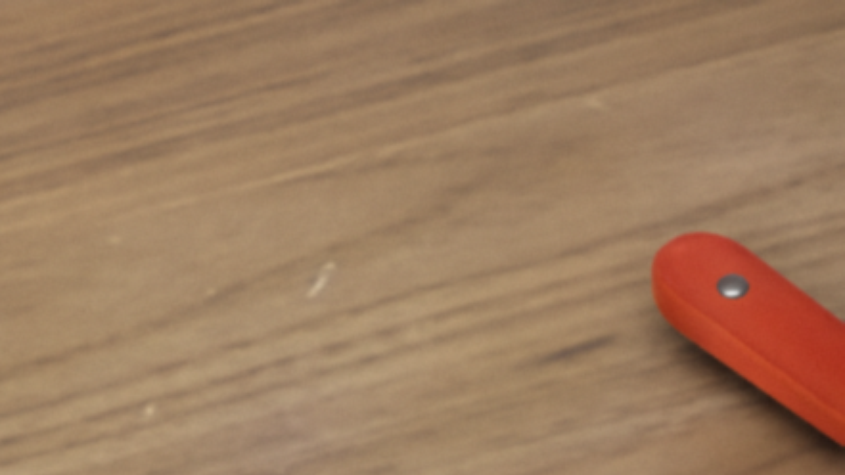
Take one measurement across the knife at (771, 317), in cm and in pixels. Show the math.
Actual size ≈ 1.8 cm
Edges: (734, 371), (795, 284)
Apparent size = √((795 - 734)² + (371 - 284)²) = 106 px
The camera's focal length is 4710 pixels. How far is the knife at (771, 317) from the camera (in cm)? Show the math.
Depth = focal length × actual size / apparent size = 4710 × 1.8 / 106 = 80.0 cm
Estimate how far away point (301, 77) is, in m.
0.884
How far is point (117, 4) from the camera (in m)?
0.900
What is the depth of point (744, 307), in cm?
81.0
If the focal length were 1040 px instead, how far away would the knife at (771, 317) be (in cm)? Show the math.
Depth = focal length × actual size / apparent size = 1040 × 1.8 / 106 = 17.7 cm
